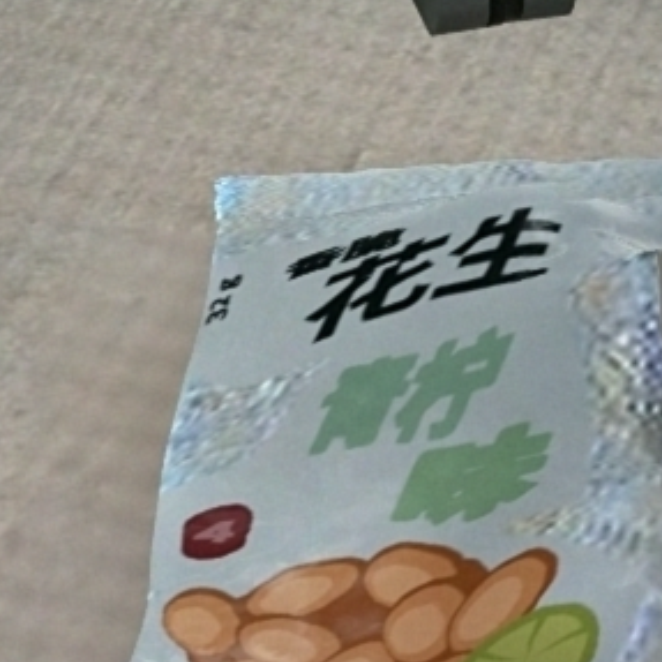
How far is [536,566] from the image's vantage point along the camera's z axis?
1.722 feet

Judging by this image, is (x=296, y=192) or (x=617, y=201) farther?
(x=296, y=192)

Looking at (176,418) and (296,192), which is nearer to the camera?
(176,418)

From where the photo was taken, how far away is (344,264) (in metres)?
0.598

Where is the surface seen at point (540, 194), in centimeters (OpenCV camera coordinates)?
(3.5, -2.3, 58.6)

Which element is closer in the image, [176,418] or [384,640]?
[384,640]

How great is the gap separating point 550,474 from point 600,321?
1.15 inches

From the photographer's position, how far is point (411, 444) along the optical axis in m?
0.559

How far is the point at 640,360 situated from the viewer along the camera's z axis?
0.551 metres

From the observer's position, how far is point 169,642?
53.2cm

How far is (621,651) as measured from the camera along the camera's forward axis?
1.666 feet

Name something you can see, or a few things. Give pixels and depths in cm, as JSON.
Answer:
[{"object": "white snack bag", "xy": [333, 635], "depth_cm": 53.1}]

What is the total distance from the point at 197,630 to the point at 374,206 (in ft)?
0.382

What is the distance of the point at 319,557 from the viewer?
1.790ft

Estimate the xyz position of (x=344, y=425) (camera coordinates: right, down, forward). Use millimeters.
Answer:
(2, 15, 566)

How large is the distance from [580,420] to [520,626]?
0.147 feet

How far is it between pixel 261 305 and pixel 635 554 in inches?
4.28

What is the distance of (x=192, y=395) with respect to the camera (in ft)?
1.947
